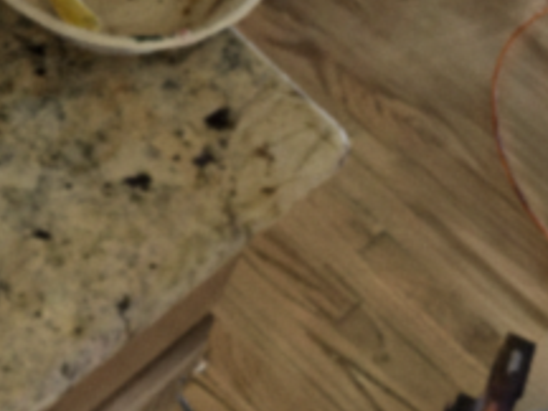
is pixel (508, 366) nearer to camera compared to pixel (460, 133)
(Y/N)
Y
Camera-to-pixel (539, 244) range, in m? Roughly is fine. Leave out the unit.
2.2
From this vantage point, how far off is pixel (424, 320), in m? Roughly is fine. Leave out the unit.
2.1
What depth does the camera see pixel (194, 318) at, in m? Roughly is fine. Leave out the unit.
1.1
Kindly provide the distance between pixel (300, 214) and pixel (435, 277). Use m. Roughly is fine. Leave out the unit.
0.2
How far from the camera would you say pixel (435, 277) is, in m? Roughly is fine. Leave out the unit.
2.1
